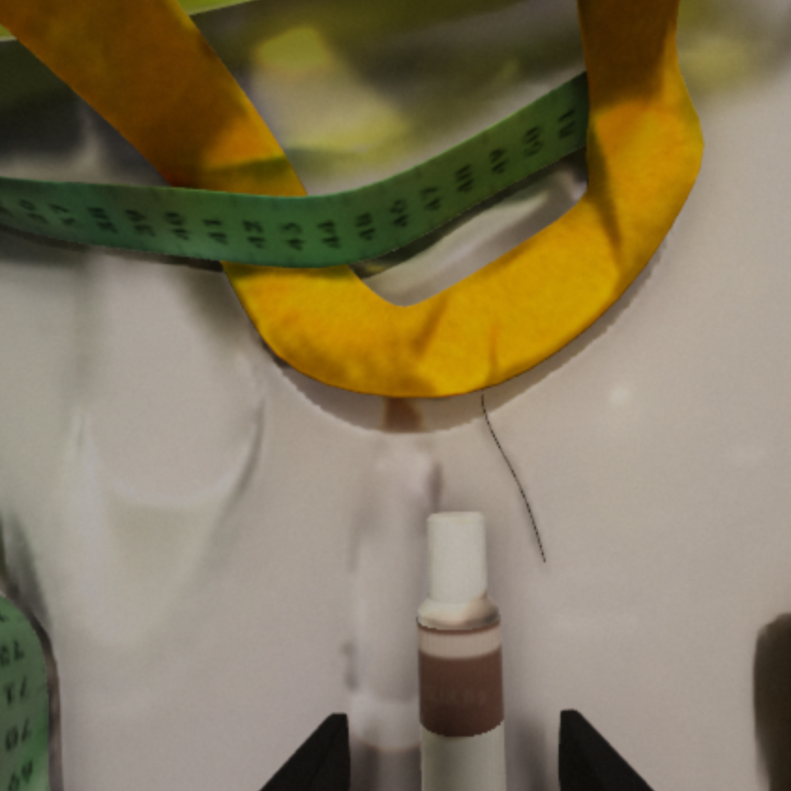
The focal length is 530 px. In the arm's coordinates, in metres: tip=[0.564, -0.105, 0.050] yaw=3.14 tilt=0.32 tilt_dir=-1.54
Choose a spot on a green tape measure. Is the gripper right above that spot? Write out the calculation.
Green tape measure: pixel (372, 223)
Spot straight below the gripper: (455, 686)
Error right in the image ≈ -0.020 m
Error up in the image ≈ 0.110 m
Image right, in the arm's axes = (cos(yaw), sin(yaw)) = (cos(3.14), sin(3.14)) = (-1.000, 0.002)
Image up, in the arm's axes = (-sin(yaw), cos(yaw)) = (-0.002, -1.000)
Move = error right × image right + error up × image up = -0.020 × (-1.000, 0.002) + 0.110 × (-0.002, -1.000) = (0.020, -0.110) m
Target = tip + move = (0.564, -0.105) + (0.020, -0.110) = (0.584, -0.215) m
Distance to move = √(0.020² + (-0.110)²) = 0.112 m
Lined up (within 0.02 m)? 0.112 ≥ 0.02, so no
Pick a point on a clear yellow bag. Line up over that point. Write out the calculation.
Clear yellow bag: pixel (623, 194)
Spot straight below the gripper: (455, 686)
Error right in the image ≈ 0.046 m
Error up in the image ≈ 0.121 m
Image right, in the arm's axes = (cos(yaw), sin(yaw)) = (cos(3.14), sin(3.14)) = (-1.000, 0.002)
Image up, in the arm's axes = (-sin(yaw), cos(yaw)) = (-0.002, -1.000)
Move = error right × image right + error up × image up = 0.046 × (-1.000, 0.002) + 0.121 × (-0.002, -1.000) = (-0.046, -0.121) m
Target = tip + move = (0.564, -0.105) + (-0.046, -0.121) = (0.518, -0.226) m
Distance to move = √((-0.046)² + (-0.121)²) = 0.129 m
Already lined up (within 0.02 m)? 0.129 ≥ 0.02, so no
